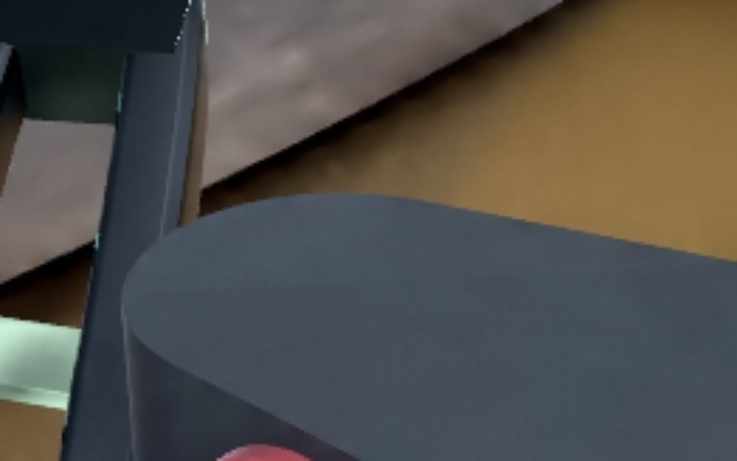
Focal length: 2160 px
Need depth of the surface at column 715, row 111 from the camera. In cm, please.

The camera is 32 cm from the surface at column 715, row 111.

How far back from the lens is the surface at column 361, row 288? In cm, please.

13 cm or so.

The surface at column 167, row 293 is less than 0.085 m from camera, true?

no

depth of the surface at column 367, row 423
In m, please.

Depth: 0.12 m.

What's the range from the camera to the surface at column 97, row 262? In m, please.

0.16 m, roughly.

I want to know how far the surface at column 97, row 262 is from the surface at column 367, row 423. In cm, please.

Roughly 4 cm in a straight line.

